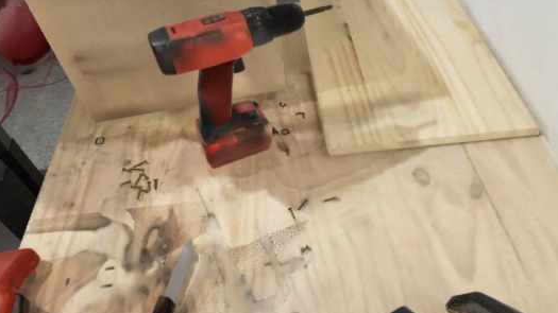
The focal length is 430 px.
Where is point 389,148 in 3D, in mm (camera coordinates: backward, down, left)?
(-673, -14, -176)

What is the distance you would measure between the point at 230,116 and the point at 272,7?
0.168 meters

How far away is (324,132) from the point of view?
68.9 cm

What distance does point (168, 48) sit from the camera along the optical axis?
1.682 feet

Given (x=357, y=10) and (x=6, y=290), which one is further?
(x=357, y=10)

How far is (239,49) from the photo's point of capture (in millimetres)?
547

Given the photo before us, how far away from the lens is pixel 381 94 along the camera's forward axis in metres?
0.737

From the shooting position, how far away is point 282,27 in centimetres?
55.4

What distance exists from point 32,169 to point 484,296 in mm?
1153

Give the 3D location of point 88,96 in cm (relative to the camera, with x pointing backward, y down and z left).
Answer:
(-72.5, -10.0, 31.2)

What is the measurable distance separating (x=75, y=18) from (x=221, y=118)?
0.816 feet

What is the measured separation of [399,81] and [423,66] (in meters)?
0.065

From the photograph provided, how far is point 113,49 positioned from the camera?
0.671 meters

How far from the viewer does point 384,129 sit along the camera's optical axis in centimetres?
68.2

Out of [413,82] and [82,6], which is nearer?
[82,6]

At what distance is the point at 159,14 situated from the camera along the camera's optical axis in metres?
0.644

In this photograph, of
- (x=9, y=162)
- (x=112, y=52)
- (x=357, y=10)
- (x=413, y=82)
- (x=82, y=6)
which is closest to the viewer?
(x=82, y=6)
